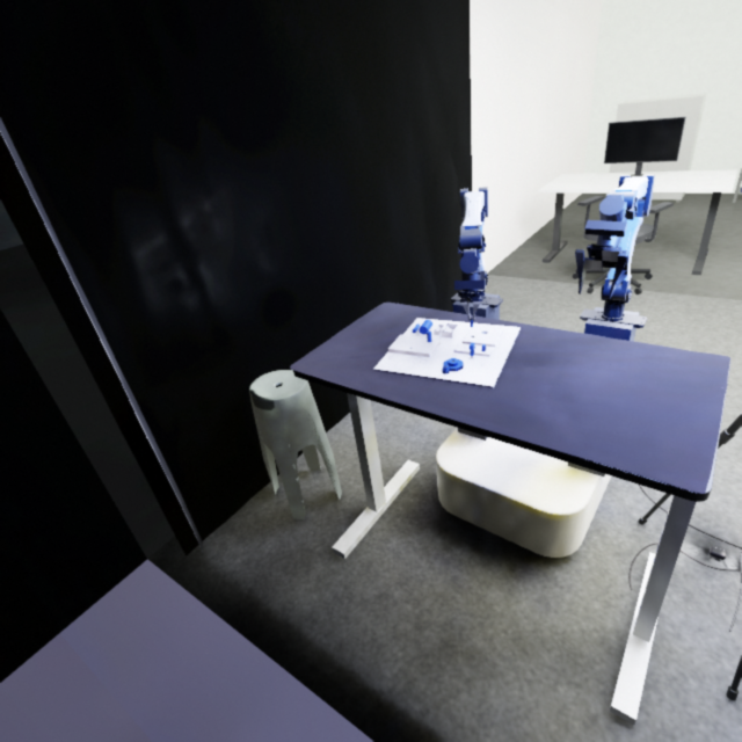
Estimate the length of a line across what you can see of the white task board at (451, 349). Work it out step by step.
Actual span ≈ 38.2 cm
Endpoints: (394, 341), (507, 358)
Span in pixels = √((507 - 394)² + (358 - 341)²) = 114 px
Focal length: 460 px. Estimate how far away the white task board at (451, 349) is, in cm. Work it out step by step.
Depth = focal length × actual span / span in pixels = 460 × 38.2 / 114 = 154.1 cm
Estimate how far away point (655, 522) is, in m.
1.976
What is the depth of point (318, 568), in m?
1.993
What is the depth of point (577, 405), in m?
1.199
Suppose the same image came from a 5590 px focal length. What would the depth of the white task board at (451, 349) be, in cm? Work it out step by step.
Depth = focal length × actual span / span in pixels = 5590 × 38.2 / 114 = 1873.1 cm
